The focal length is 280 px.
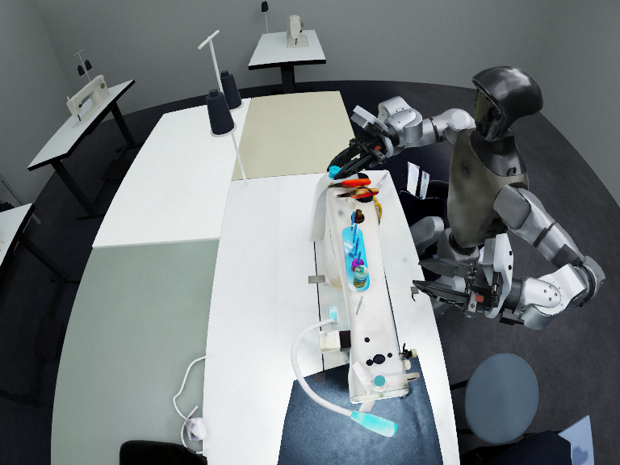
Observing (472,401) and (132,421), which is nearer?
(132,421)

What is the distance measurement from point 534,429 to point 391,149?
1.66 metres

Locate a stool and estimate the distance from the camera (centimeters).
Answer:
[504,383], 67.9 centimeters

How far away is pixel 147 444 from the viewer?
0.42 m

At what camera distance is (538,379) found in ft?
3.40

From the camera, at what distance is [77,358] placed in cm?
57.1

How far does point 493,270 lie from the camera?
0.801 ft

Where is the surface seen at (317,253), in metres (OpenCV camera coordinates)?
(0.021, 0.059, 0.761)

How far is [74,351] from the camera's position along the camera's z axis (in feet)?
1.91

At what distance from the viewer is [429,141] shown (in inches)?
24.32

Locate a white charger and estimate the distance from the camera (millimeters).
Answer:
[194, 426], 470 millimeters

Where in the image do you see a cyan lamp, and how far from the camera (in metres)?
[374, 426], 0.335 metres

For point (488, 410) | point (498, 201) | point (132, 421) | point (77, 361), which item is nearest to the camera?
point (498, 201)

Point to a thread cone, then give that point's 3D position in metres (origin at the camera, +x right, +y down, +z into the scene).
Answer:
(215, 112), at (-0.232, -0.295, 0.612)

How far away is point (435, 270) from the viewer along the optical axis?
0.35 m

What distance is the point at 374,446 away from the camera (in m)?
0.45

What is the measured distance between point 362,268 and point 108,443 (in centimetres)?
78.2

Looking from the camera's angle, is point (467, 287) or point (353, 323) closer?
point (467, 287)

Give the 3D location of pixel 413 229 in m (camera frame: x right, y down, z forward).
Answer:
(0.365, -0.010, 0.929)

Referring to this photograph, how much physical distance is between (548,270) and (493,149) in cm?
169.4

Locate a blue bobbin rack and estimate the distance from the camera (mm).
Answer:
(357, 251), 476 mm

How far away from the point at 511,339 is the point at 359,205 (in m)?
1.40
